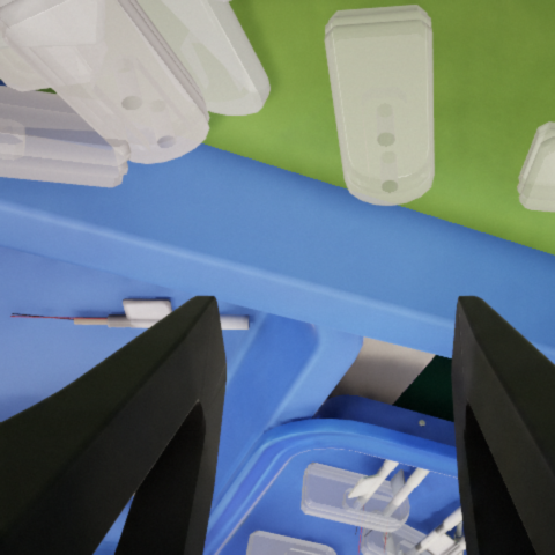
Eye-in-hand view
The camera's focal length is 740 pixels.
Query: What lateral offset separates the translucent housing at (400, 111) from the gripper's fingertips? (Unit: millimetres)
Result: My estimate is 11 mm to the right.
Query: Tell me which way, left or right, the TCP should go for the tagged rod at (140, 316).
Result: My answer: left.
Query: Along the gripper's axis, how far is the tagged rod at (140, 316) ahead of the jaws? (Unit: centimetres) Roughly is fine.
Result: 12 cm along the approach axis.
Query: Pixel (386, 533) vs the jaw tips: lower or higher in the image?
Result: Pixel (386, 533) is lower in the image.
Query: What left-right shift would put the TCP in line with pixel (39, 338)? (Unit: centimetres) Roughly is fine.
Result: Close to 11 cm to the left.
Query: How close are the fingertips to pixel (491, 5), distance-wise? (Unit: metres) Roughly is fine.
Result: Close to 0.08 m.
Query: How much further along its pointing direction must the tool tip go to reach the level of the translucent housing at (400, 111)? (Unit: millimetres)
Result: The translucent housing at (400, 111) is 69 mm ahead.
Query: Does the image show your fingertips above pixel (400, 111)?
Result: No.
